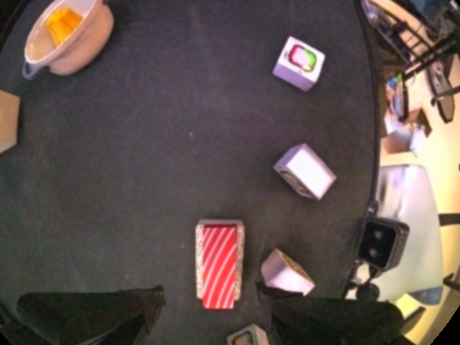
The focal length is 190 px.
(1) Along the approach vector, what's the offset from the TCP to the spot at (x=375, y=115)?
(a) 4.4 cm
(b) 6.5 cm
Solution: b
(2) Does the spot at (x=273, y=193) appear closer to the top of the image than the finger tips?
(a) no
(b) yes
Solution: b
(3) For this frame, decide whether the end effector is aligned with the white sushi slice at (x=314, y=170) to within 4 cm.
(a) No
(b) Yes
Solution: a
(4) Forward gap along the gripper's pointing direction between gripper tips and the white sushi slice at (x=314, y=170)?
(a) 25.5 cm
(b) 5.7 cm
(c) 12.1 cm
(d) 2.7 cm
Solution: d
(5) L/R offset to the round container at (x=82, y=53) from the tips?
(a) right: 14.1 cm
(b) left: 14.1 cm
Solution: b
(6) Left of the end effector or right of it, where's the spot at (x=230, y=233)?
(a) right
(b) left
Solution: a
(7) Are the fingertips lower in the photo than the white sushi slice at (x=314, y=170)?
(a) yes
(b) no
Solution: a
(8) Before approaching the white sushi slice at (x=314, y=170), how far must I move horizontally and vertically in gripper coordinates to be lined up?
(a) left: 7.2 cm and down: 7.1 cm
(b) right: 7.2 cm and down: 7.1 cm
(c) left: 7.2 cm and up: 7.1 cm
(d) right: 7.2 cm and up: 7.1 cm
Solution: d
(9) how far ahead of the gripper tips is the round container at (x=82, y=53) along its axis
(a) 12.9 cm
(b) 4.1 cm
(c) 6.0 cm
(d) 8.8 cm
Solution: b
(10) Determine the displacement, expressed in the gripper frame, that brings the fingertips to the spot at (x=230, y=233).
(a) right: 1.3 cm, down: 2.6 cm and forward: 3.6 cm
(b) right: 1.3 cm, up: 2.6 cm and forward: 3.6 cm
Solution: b
